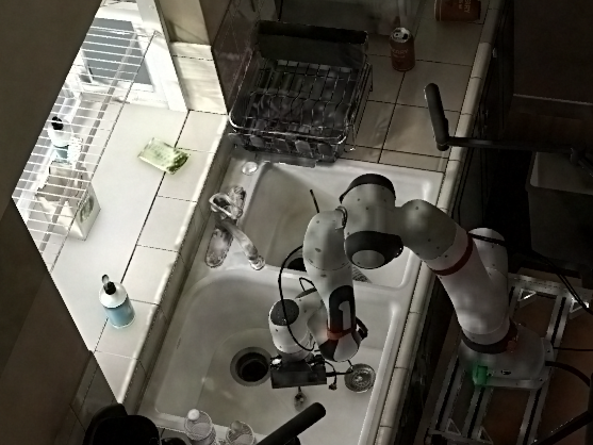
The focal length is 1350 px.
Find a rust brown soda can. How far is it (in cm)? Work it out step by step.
Pixel: (398, 48)
Opposite edges: (400, 27), (404, 72)
Apparent size = sqrt((404 - 400)^2 + (72 - 27)^2) = 45 px
Physical size: about 12.6 cm
Depth = focal length * physical size / apparent size = 1350 * 12.6 / 45 = 378.0 cm
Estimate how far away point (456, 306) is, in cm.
297.1
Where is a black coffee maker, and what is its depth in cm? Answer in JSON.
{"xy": [110, 440], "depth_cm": 291.3}
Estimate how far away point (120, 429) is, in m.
2.923
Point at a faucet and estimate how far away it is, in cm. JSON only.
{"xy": [223, 235], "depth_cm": 346.2}
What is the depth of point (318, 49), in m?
3.630
